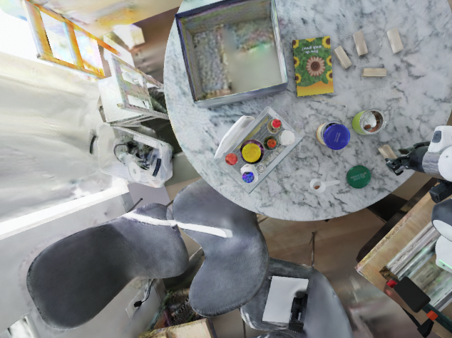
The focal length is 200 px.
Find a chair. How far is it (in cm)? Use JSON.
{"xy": [230, 257], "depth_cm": 104.5}
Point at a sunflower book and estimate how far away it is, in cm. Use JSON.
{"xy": [307, 62], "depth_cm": 68.8}
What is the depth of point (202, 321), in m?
1.184
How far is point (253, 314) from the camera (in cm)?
113.8
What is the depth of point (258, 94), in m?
0.688
